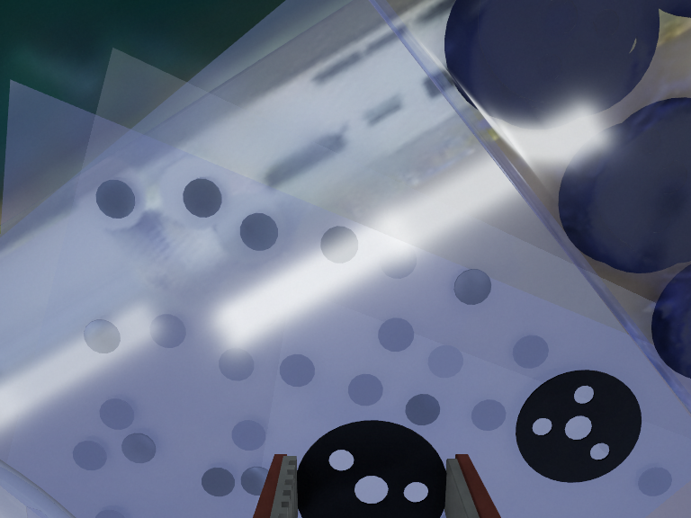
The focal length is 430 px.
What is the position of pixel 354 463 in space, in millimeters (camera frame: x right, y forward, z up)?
(3, 128, -61)

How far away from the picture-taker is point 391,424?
126mm

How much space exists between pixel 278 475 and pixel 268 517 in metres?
0.01

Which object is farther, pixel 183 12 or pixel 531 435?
pixel 531 435

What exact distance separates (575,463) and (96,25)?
23.0 cm

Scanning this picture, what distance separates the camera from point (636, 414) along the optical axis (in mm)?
159

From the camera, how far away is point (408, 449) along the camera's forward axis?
0.13 metres

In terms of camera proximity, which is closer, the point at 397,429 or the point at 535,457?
the point at 397,429

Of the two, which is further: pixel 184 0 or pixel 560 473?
pixel 560 473

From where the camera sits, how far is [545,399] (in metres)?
0.16

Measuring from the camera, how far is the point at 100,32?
142 millimetres

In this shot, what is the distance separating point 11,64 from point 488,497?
7.84 inches

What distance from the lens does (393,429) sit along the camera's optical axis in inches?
4.97

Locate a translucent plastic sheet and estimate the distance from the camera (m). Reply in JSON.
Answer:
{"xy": [65, 142], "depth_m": 0.141}

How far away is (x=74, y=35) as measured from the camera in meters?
0.14

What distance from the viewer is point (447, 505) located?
128 mm

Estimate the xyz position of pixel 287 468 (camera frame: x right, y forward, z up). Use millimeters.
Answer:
(-17, 124, -60)

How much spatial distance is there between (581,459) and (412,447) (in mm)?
81
